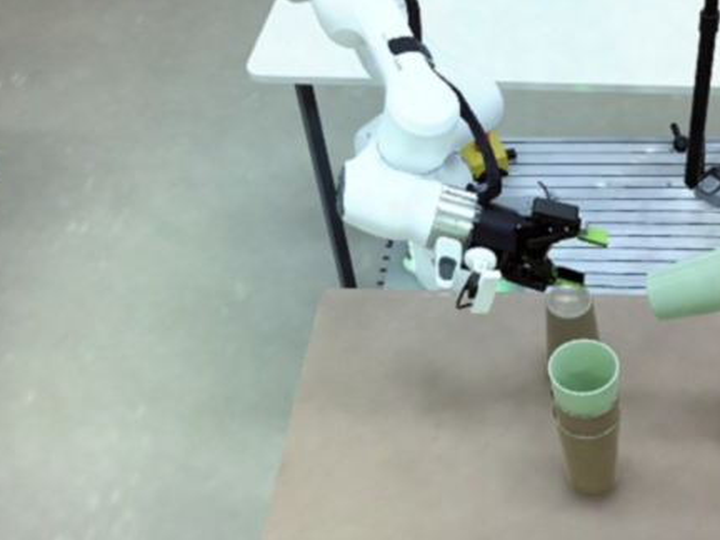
Of the brown cup seen at 600,462 and point 425,15, which sits deeper in the scene?
point 425,15
Of point 309,234 and the green cup seen at 594,387, which sits deeper in the scene?
point 309,234
Of point 359,510 and point 295,374, which sits deeper in the scene?
point 295,374
What's the camera's distance to point 652,392? Report lengths in meters.
1.99 m
What depth would a depth sensor at the camera report for point 445,275? Report lengths in meters.
1.73 m
What's the depth to point 519,530? Report lengths in meters.
1.87 m
